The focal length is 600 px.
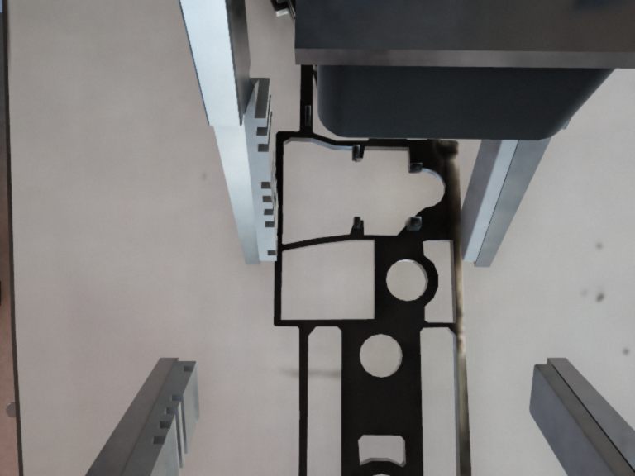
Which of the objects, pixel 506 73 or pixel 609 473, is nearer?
pixel 506 73

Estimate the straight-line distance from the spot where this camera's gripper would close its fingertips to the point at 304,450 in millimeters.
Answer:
28

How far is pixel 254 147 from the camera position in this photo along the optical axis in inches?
4.40

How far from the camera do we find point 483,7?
4.1 cm

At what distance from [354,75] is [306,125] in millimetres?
100

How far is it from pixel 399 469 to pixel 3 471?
52.0 centimetres

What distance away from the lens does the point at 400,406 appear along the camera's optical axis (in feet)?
0.445

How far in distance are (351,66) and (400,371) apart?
10.3 centimetres

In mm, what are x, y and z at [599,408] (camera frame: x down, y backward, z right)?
(29, -100, 47)

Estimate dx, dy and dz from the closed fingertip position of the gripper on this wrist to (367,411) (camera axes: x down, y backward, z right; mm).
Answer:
(10, -18, 2)

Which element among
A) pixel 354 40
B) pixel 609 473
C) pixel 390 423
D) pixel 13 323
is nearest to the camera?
pixel 354 40

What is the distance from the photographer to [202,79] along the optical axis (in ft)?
0.315

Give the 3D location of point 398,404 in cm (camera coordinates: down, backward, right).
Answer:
(3.8, -13.6, 1.8)

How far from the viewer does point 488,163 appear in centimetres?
11.9

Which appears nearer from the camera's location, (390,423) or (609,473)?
(609,473)

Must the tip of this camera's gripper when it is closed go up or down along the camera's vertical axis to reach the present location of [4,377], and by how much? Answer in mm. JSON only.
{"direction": "down", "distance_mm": 97}

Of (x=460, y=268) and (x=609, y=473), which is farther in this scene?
(x=460, y=268)

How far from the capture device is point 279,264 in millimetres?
140

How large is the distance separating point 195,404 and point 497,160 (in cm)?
7.5

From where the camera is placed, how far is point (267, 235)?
0.132 metres

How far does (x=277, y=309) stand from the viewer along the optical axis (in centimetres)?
13.9

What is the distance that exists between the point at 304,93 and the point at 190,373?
0.073m

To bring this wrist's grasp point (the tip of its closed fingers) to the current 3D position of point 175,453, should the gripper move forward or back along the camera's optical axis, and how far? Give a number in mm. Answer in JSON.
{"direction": "back", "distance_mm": 19}

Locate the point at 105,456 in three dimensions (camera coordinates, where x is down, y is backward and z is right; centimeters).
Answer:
(3.2, -8.8, -3.1)

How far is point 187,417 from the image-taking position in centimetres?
10.7

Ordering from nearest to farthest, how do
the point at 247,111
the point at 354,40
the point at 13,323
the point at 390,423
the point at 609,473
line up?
the point at 354,40
the point at 609,473
the point at 247,111
the point at 390,423
the point at 13,323

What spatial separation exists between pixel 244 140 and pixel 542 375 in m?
0.071
